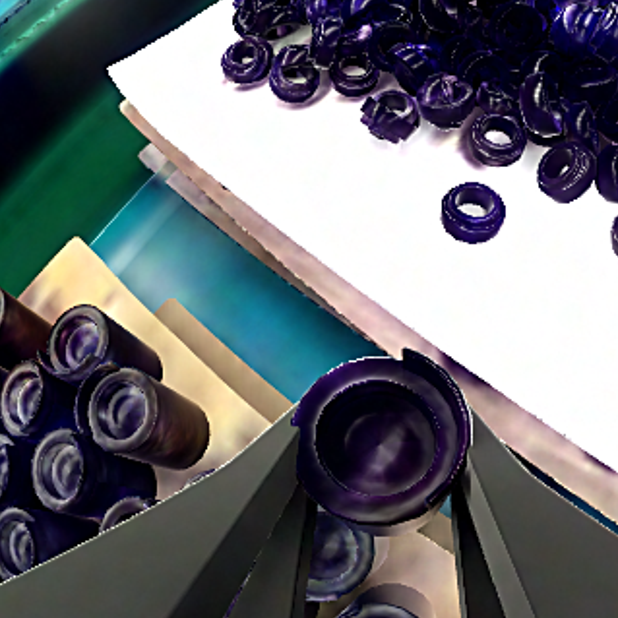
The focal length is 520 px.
- closest between point 615,537 and point 217,322: point 615,537
- closest between point 419,258 and point 219,126: point 419,258
- closest between point 95,24 and point 39,516: point 39,516
- Euclidean distance point 419,258 to point 217,322: 14 cm
- depth of point 276,247: 24 cm
- point 276,247 ↔ point 615,537 distance: 21 cm
